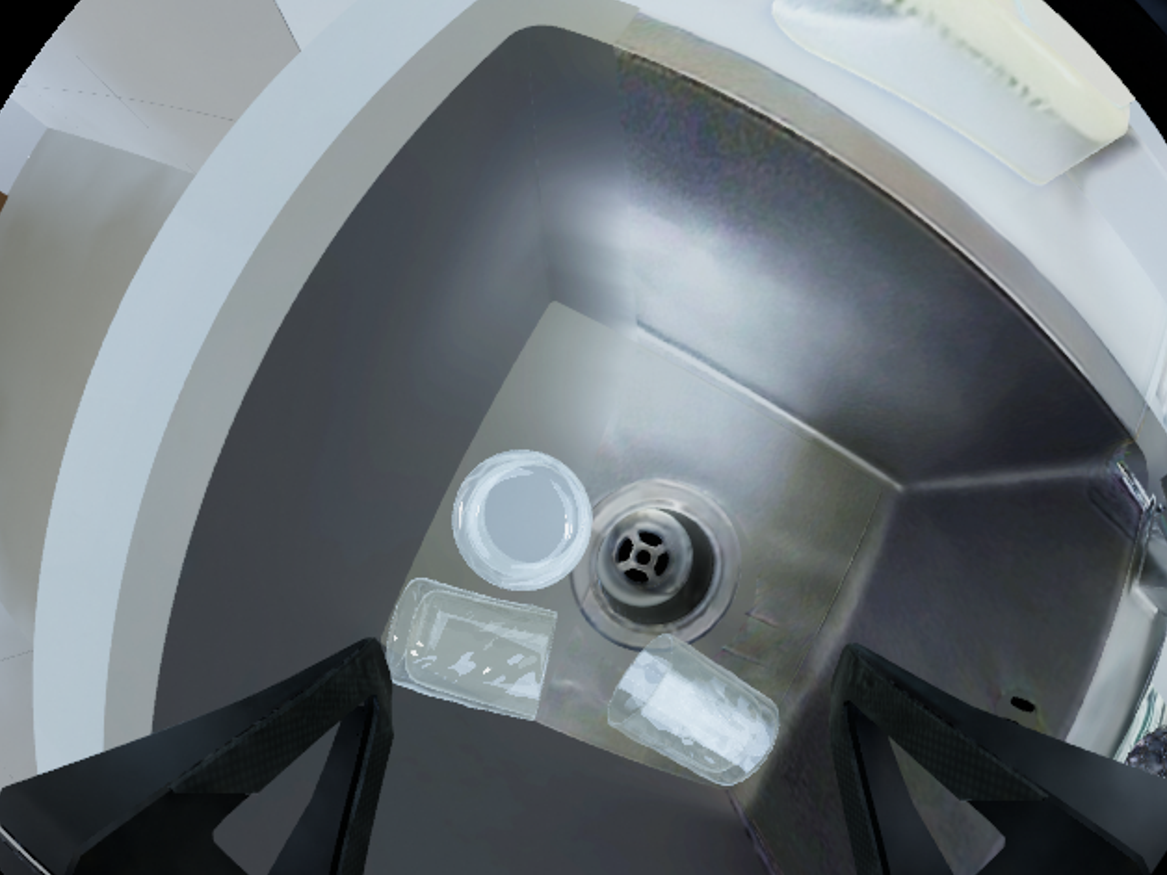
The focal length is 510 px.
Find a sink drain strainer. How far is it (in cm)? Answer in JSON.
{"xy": [642, 573], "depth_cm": 40.7}
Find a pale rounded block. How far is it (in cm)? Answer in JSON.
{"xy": [866, 25], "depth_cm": 10.9}
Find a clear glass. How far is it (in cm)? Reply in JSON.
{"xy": [723, 723], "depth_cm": 27.2}
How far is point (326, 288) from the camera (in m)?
0.118
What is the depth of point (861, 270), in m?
0.174
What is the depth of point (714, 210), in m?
0.183
